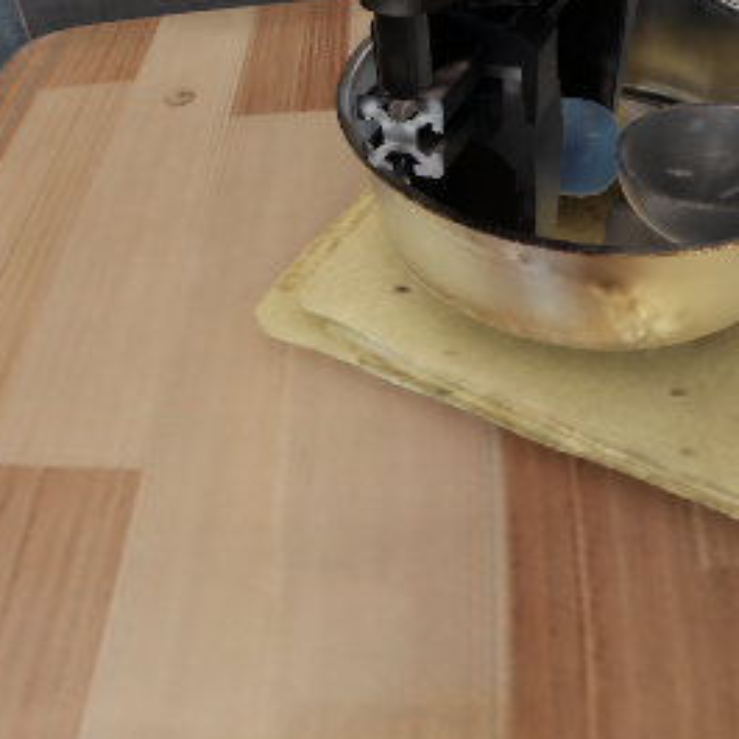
What depth would a depth sensor at the camera report for the spot at (163, 690)? 4.9 inches
What is the distance between the camera and the spot at (718, 489)? 5.3 inches
What distance separates the spot at (492, 455) from the spot at (718, 489)? 1.4 inches
